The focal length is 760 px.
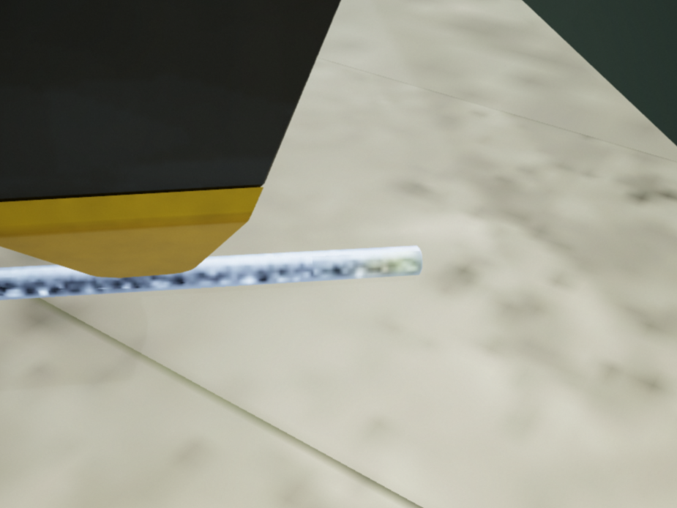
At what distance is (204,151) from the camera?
3.48 inches

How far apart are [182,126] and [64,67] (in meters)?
0.013

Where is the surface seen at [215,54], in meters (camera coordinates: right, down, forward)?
(-0.013, -0.021, 0.082)

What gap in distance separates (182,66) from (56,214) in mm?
24

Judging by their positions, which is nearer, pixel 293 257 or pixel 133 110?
pixel 133 110

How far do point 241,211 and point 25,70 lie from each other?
1.12 inches

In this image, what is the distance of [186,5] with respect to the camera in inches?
3.07

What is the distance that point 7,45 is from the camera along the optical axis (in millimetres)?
78

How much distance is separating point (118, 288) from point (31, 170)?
6.3 cm

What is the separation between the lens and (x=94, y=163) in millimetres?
87

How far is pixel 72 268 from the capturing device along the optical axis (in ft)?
0.370

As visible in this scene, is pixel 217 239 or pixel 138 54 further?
pixel 217 239

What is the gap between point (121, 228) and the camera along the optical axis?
93 millimetres

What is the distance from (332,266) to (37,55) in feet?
0.270

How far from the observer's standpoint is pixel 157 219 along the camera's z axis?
93 millimetres

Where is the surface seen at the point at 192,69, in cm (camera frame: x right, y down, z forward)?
(-1.6, -2.0, 8.2)

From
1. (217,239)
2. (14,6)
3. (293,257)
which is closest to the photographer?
(14,6)

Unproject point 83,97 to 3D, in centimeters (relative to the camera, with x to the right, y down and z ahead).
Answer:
(-2.7, -1.7, 8.2)

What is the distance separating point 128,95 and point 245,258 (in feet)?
0.230

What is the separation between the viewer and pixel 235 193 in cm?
9.2

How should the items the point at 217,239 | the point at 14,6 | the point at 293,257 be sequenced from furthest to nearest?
the point at 293,257
the point at 217,239
the point at 14,6

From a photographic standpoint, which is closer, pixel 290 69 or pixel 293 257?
pixel 290 69

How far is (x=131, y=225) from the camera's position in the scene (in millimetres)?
93
